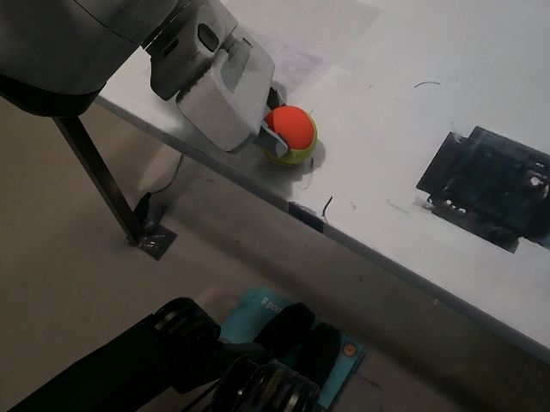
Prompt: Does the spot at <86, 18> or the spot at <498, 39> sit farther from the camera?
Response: The spot at <498, 39>

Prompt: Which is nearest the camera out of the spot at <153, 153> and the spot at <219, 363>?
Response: The spot at <219, 363>

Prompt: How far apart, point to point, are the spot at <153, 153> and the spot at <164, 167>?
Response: Roughly 3.1 inches

